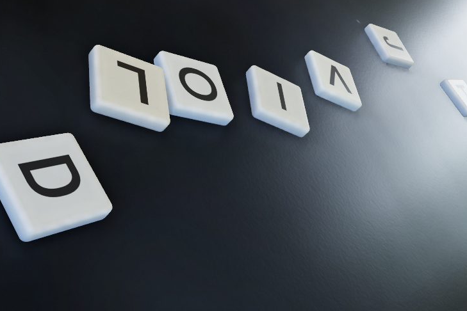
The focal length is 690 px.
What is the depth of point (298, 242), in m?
0.17
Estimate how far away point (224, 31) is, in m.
0.21
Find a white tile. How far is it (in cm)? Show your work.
Position in the image: (115, 95)
Edge pixels: (89, 76), (167, 99)
Apparent size = sqrt((167 - 89)**2 + (99 - 76)**2) = 81 px
True size ~ 1.9 cm
Depth = focal length * true size / apparent size = 690 * 1.9 / 81 = 16.2 cm
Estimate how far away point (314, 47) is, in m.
0.24
